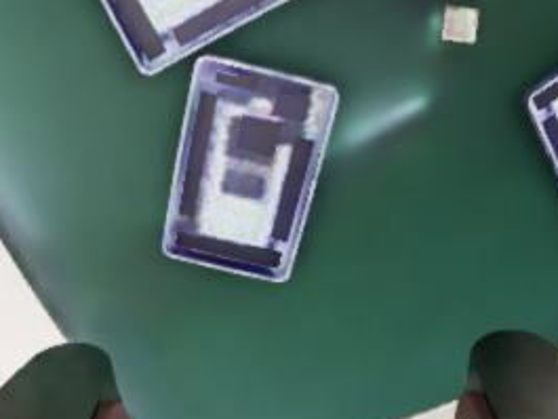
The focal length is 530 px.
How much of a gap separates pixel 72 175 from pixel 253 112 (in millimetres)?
97

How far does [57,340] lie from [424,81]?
0.243 m

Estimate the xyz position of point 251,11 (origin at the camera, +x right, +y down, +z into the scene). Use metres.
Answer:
(-0.012, -0.084, 0.214)

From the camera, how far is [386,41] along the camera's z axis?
221 mm

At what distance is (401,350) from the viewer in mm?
293

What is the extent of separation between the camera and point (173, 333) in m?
0.287

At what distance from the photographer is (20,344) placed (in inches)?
11.25

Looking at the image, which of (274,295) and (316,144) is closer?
(316,144)

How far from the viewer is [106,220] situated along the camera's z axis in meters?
0.258

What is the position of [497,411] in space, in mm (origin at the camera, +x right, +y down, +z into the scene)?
(41, 39, 90)

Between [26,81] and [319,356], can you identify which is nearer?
[26,81]

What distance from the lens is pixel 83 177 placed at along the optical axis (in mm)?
248

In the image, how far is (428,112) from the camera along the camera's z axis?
0.234m

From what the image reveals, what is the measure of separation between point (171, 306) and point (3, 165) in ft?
0.381

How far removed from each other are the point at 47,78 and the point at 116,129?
1.66 inches

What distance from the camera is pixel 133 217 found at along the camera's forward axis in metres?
0.257

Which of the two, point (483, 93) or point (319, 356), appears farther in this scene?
point (319, 356)
